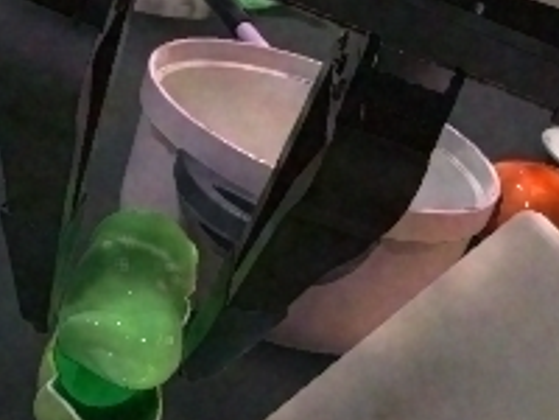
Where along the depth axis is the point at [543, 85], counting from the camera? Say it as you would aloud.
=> Two hundred forty-nine millimetres.
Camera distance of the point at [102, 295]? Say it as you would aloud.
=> Two hundred sixty-six millimetres.
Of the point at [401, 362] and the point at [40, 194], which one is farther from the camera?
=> The point at [40, 194].
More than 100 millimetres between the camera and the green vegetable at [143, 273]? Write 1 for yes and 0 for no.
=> 1
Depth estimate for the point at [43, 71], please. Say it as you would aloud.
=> Two hundred forty-three millimetres.
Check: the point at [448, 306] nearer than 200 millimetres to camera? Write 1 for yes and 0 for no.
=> 1
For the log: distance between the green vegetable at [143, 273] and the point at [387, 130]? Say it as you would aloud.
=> Sixty millimetres.
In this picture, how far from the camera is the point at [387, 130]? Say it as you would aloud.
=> Two hundred fifty-three millimetres.
